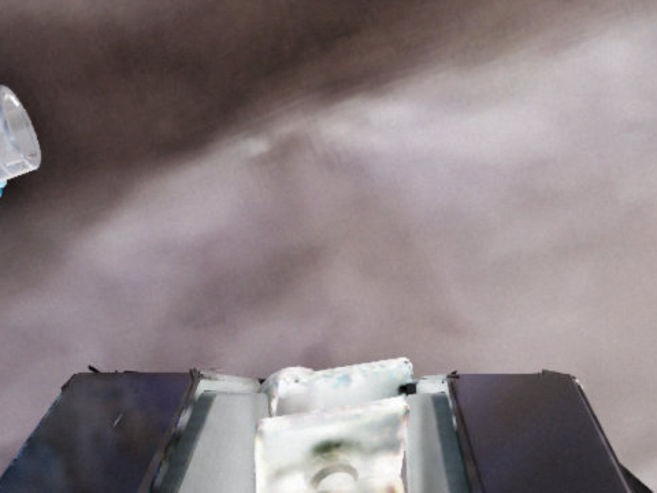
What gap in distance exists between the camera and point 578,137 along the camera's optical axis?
11.2 centimetres

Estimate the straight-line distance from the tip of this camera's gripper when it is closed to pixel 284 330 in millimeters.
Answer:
27

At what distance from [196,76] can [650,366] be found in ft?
0.213

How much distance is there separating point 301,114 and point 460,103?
16 millimetres

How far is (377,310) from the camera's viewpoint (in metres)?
0.118

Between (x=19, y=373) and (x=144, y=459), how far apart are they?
70 millimetres

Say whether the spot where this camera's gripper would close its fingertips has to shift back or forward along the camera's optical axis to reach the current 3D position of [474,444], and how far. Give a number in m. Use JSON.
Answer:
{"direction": "back", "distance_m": 0.040}

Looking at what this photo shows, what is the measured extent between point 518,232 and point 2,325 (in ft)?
0.185

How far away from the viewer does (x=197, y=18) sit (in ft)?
0.332

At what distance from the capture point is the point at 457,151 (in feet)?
0.362

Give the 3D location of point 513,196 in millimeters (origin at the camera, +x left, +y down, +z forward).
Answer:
(-20, -5, 114)

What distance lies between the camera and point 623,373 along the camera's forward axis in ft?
0.415

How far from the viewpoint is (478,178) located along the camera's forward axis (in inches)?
4.42

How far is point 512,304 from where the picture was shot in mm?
120

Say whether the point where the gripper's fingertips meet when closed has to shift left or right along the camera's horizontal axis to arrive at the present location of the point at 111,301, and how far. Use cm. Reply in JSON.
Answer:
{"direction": "left", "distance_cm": 2.4}

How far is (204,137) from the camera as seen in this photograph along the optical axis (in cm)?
10.6

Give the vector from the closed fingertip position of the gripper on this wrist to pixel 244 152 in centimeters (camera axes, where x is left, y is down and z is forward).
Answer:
(0.9, -2.3, 1.6)

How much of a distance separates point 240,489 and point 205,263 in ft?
0.150

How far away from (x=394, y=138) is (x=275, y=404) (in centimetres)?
3.5

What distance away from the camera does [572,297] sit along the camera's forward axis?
12.1 centimetres

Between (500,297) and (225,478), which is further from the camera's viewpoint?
(500,297)

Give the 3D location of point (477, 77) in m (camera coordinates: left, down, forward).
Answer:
(-0.015, -0.017, 0.107)

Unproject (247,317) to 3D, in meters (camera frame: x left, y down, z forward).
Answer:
(0.009, 0.008, 0.116)

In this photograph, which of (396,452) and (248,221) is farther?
(248,221)
